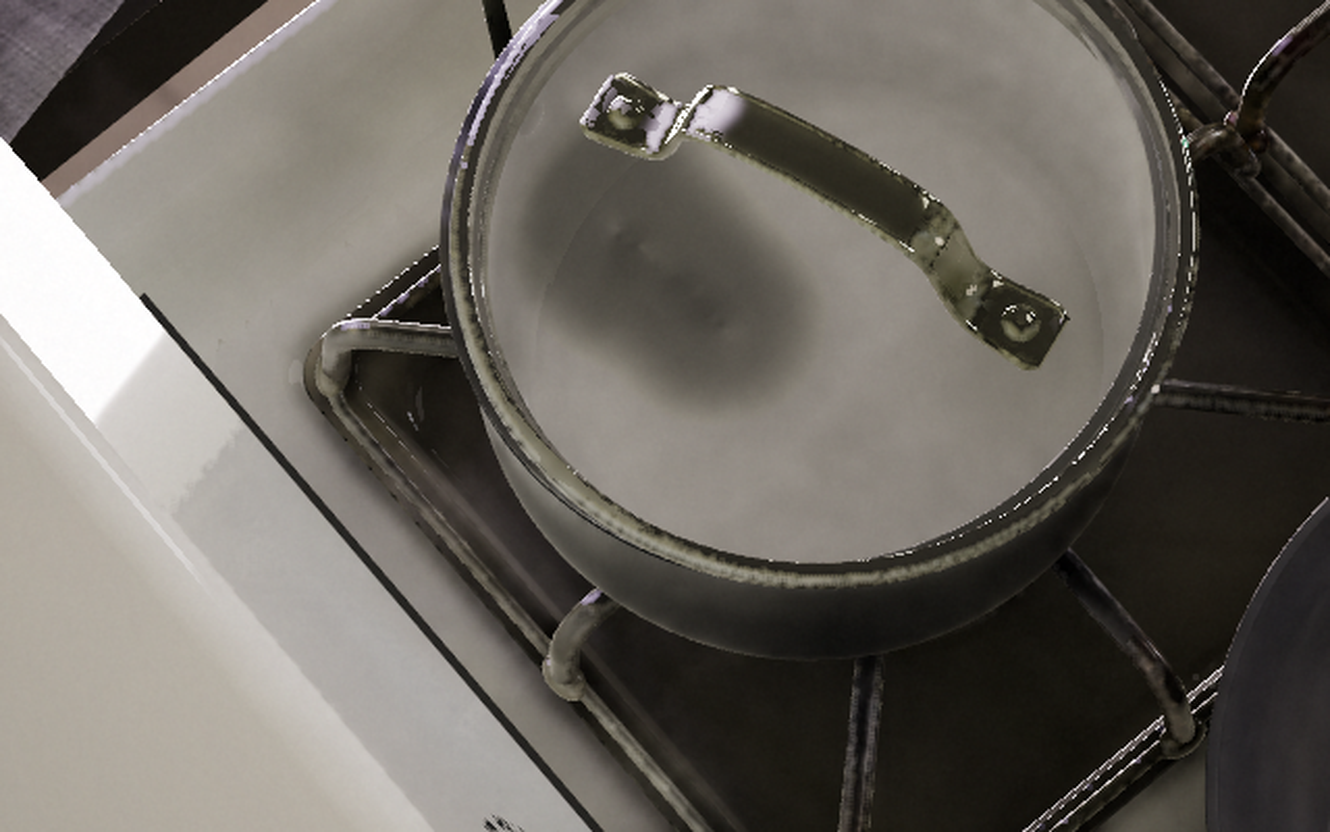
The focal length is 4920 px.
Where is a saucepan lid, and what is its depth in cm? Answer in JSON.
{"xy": [767, 304], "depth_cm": 109.9}
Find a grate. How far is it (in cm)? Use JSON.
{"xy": [1270, 71], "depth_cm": 122.1}
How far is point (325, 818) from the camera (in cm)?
92.1
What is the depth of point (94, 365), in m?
1.007
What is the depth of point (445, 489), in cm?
123.6
